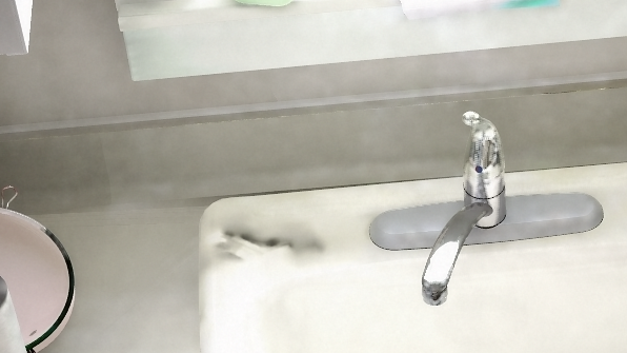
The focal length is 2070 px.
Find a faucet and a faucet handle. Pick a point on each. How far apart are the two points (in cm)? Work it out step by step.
Faucet: at (541, 214), depth ~ 225.9 cm
Faucet handle: at (478, 152), depth ~ 217.9 cm
Offset in the image plane ~ 9.5 cm
Depth offset = 225.9 - 217.9 = 8.0 cm
Distance = sqrt(offset in the image plane**2 + depth offset**2) = sqrt(9.5**2 + 8.0**2) = 12.4 cm
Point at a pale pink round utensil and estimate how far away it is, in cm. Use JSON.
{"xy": [35, 285], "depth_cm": 224.2}
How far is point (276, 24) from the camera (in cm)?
218.7
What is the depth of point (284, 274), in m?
2.237
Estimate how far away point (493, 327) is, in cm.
229.0
